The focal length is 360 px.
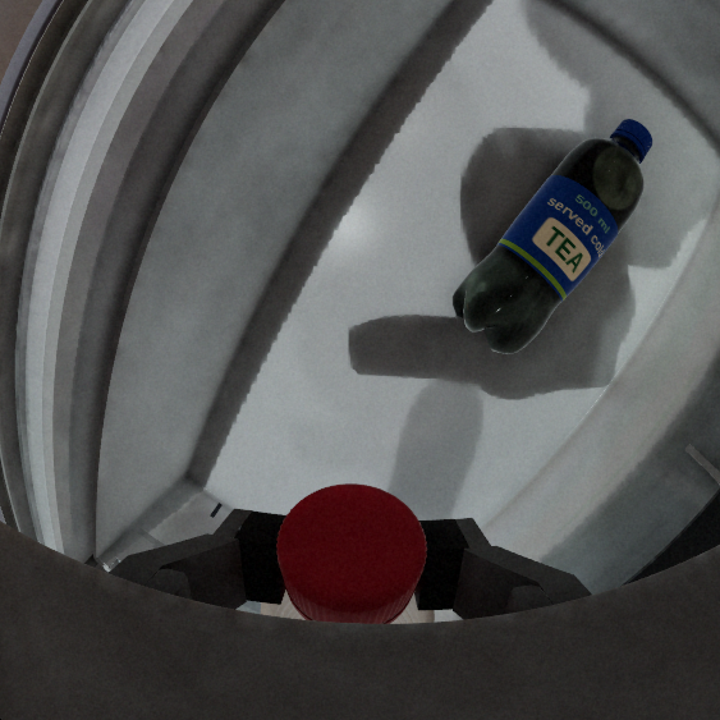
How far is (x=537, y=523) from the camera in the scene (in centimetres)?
26.3

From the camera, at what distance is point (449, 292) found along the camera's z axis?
265 millimetres

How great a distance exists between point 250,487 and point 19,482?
0.825ft

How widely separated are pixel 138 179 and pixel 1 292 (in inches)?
2.72

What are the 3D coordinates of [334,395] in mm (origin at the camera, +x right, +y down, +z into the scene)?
(-22, 31, 307)

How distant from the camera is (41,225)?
0.269 feet

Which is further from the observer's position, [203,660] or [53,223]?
[53,223]

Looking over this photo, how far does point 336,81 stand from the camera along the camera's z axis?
0.165 meters

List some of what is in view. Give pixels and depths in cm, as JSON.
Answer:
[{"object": "drink container", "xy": [553, 219], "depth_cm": 18.4}]

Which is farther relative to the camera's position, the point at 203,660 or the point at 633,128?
the point at 633,128

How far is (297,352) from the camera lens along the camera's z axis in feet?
0.981

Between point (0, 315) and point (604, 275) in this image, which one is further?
point (604, 275)

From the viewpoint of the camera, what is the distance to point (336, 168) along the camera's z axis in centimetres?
24.6

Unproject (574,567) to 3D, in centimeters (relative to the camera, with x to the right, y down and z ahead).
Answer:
(15.8, 15.5, 20.0)

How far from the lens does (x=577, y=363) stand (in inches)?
10.44

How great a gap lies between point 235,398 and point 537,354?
272mm

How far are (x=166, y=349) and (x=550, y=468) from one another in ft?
1.070

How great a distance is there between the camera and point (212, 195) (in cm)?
15.0
